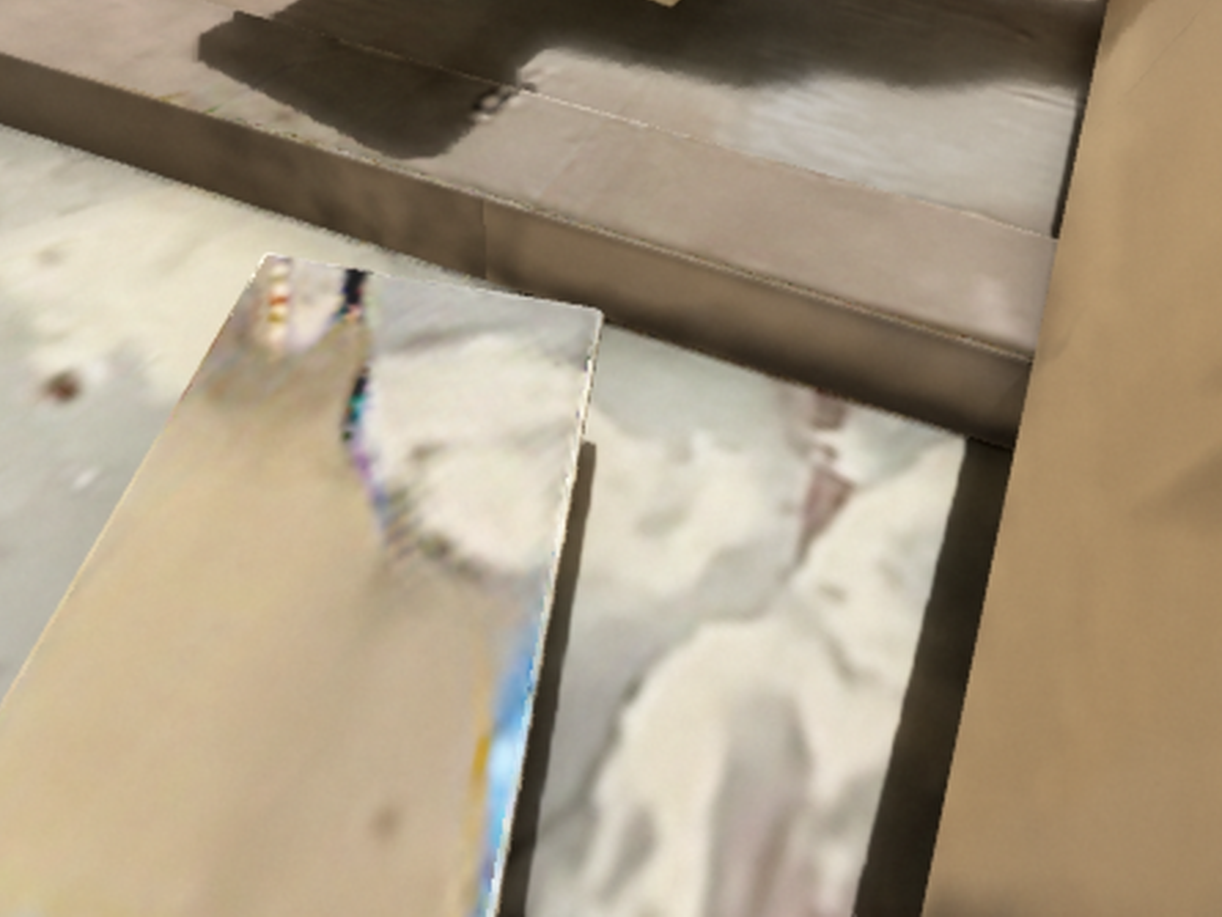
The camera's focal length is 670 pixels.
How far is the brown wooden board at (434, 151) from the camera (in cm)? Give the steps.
True size ≈ 4.1 cm
Edge pixels: (405, 255), (458, 71)
Size in pixels = √((458 − 405)² + (255 − 71)²) = 191 px
Depth = focal length × true size / size in pixels = 670 × 4.1 / 191 = 14.4 cm
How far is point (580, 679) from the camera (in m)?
0.105
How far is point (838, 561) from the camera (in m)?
0.117
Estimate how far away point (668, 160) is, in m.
0.134
